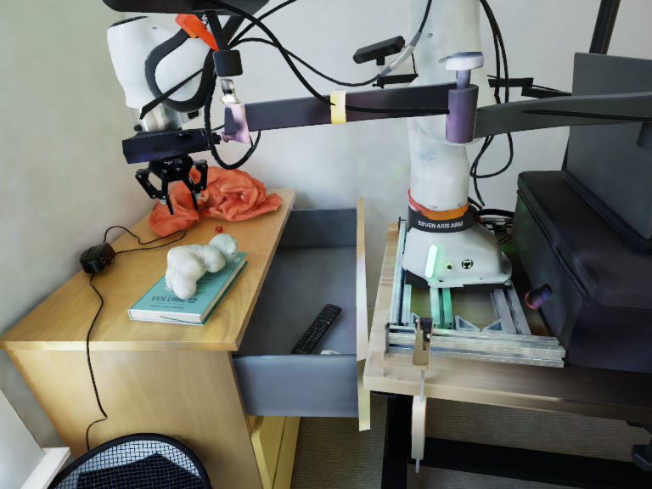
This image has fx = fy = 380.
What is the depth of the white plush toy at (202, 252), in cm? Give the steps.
True size ≈ 17.0 cm
Endpoints: (166, 286), (224, 233)
Size in the image = sqrt((224 - 166)^2 + (286 - 233)^2) = 79 px
Distance from the camera = focal length * true size / size in the image = 380 * 17.0 / 79 = 81.8 cm
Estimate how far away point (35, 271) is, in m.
0.844
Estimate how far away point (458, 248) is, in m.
0.739
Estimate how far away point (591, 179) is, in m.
0.723
